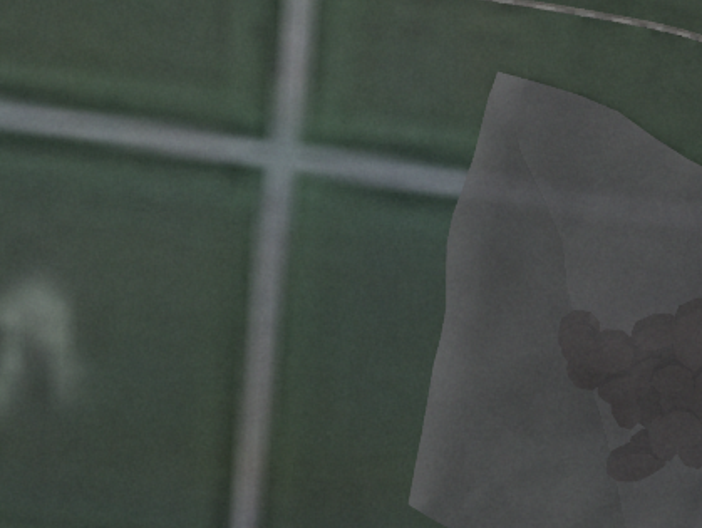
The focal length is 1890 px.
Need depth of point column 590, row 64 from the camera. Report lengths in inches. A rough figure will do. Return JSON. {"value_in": 7}
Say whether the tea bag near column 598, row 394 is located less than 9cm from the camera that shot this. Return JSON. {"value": false}
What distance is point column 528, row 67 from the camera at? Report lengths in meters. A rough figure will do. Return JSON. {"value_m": 0.18}
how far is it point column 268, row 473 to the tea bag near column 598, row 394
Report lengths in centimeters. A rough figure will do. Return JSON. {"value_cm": 4}
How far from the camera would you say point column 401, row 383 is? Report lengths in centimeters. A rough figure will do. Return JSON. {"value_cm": 20}
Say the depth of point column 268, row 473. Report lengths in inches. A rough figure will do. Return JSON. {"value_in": 8}
